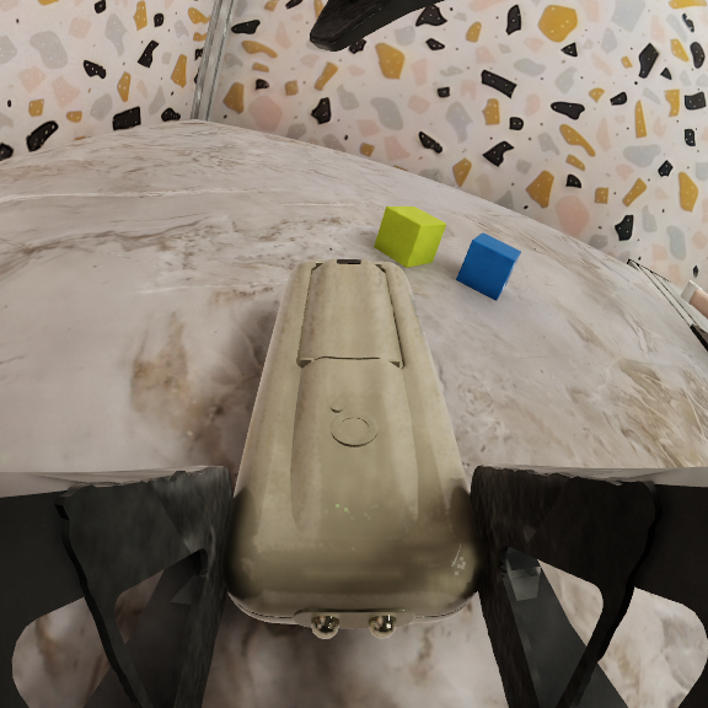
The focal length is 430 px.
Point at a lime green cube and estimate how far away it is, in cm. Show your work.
Pixel: (402, 231)
Endpoints: (379, 225), (437, 247)
Size in the image = sqrt((437 - 379)**2 + (247 - 225)**2) = 62 px
Physical size ~ 4.0 cm
Depth = focal length * physical size / size in the image = 430 * 4.0 / 62 = 27.7 cm
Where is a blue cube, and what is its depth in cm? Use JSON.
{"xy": [491, 278], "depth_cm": 25.1}
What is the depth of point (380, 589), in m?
0.061
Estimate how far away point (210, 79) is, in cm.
56.6
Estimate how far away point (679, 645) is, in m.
0.087
